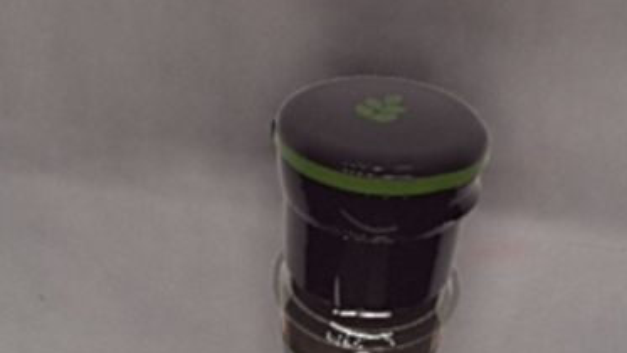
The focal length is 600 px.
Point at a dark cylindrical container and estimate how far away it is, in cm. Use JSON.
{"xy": [347, 227], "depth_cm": 10.2}
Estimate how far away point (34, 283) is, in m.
0.172
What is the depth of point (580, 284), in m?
0.154
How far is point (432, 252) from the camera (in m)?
0.108
